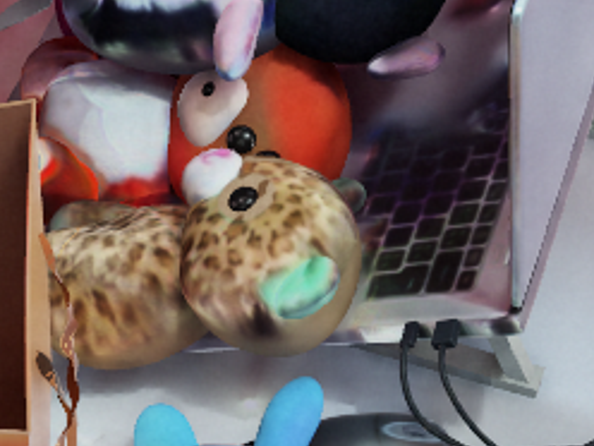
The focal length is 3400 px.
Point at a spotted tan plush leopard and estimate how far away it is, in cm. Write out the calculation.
Location: (142, 291)
Endpoints: (201, 153), (214, 335)
Span in pixels = √((214 − 201)² + (335 − 153)²) = 182 px
Real span ≈ 10.2 cm
Distance from the camera = focal length × real span / span in pixels = 3400 × 10.2 / 182 = 190.5 cm
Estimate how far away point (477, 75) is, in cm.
200.4
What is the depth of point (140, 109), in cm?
198.0
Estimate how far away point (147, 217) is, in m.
1.911
